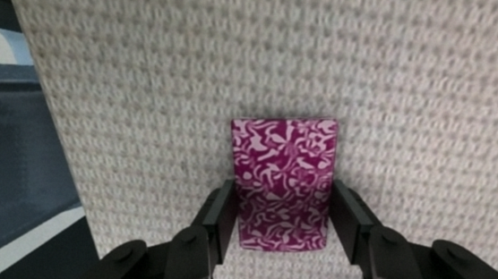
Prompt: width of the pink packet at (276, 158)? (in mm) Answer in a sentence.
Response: To grasp the pink packet at (276, 158), the gripper must open about 55 mm.

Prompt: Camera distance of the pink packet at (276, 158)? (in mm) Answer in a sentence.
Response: Measured from the camera, the pink packet at (276, 158) is 90 mm away.

